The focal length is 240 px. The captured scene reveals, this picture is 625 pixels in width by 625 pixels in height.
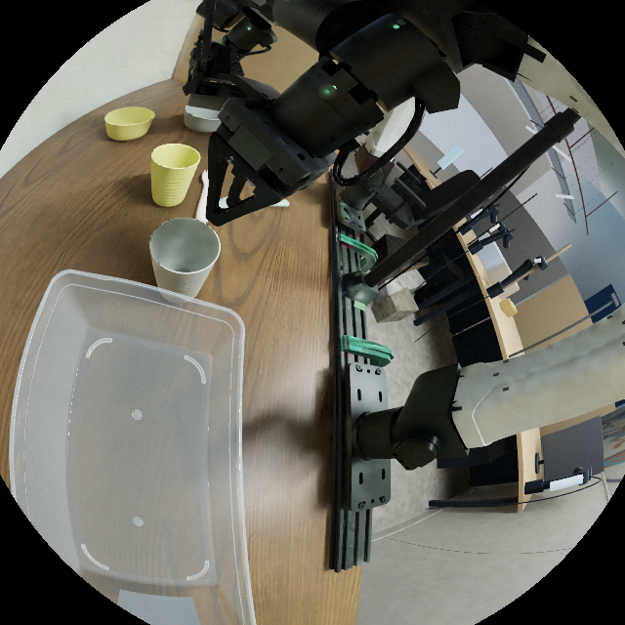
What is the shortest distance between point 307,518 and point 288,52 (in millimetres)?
1248

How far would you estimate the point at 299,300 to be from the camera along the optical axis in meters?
0.377

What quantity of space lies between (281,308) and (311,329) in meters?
0.055

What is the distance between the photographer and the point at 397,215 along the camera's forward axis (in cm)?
153.5

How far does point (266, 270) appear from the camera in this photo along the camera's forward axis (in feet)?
1.208

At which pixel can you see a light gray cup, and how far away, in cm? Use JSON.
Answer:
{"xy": [177, 251], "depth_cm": 26.2}

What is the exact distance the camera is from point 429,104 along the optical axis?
9.0 cm

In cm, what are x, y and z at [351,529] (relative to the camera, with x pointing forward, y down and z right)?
(22.5, 28.6, 5.1)

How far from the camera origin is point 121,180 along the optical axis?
0.283m

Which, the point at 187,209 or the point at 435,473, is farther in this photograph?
the point at 435,473

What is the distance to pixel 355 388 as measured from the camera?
301mm

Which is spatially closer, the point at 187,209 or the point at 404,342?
the point at 187,209

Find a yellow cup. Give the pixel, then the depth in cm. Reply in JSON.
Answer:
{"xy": [178, 165], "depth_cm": 30.2}

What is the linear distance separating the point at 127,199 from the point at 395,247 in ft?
6.202

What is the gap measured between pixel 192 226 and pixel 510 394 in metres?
0.337

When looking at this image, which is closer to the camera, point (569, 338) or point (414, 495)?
point (569, 338)

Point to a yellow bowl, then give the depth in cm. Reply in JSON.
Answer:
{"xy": [130, 122], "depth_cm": 32.8}

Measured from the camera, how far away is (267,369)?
0.299 meters

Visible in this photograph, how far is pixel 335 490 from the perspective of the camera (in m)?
0.258

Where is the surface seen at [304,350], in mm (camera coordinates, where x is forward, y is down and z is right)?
(341, 53, -12)
